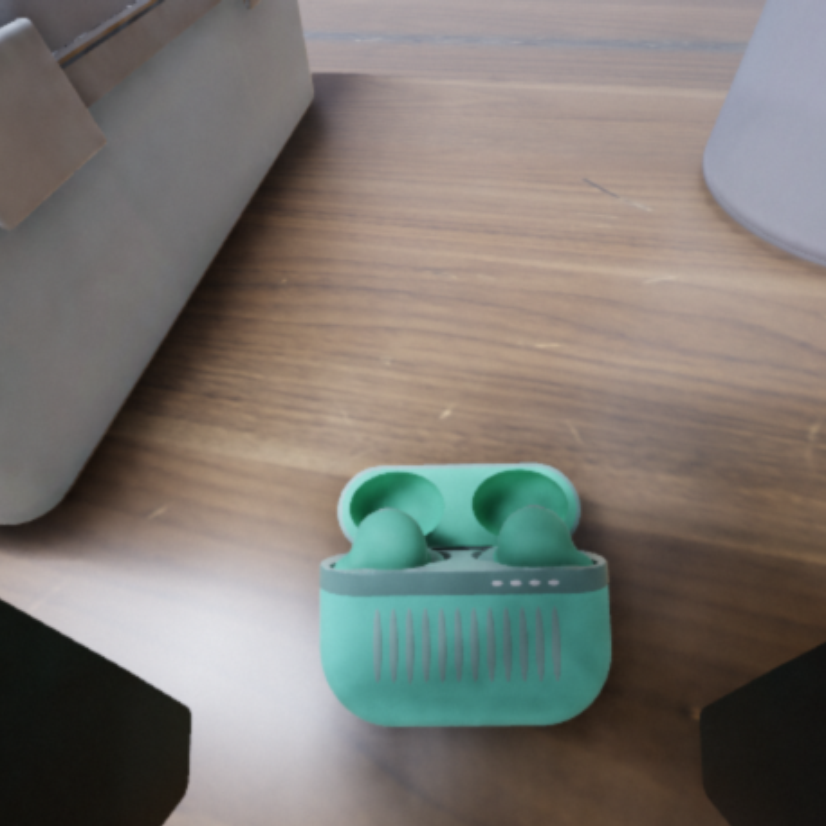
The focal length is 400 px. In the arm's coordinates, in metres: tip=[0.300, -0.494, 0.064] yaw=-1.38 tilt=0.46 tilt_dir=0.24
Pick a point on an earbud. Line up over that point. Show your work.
Earbud: pixel (403, 534)
Spot straight below the gripper: (445, 721)
Offset right in the image ≈ -0.007 m
Offset up in the image ≈ 0.032 m
Image right, in the arm's axes = (cos(yaw), sin(yaw)) = (cos(-1.38), sin(-1.38)) = (0.190, -0.982)
Image up, in the arm's axes = (-sin(yaw), cos(yaw)) = (0.982, 0.190)
Move = offset right × image right + offset up × image up = -0.007 × (0.190, -0.982) + 0.032 × (0.982, 0.190) = (0.030, 0.013) m
New position = tip + move = (0.300, -0.494) + (0.030, 0.013) = (0.330, -0.481) m
Distance to move = √(0.030² + 0.013²) = 0.033 m
Lined up to begin with (within 0.02 m)? 0.033 ≥ 0.02, so no
